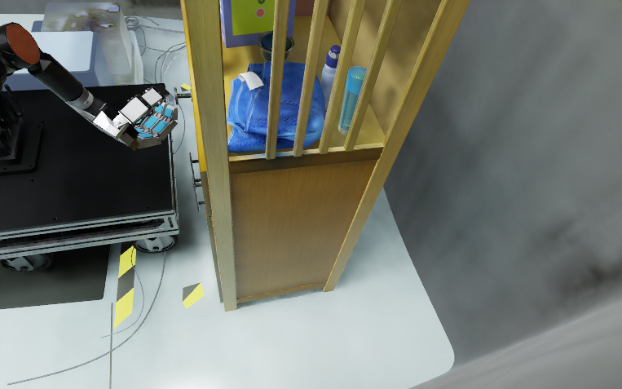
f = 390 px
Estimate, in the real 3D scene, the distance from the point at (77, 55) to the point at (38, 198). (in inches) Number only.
20.6
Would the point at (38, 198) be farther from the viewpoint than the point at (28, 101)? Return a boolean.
False
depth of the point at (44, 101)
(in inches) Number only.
47.4
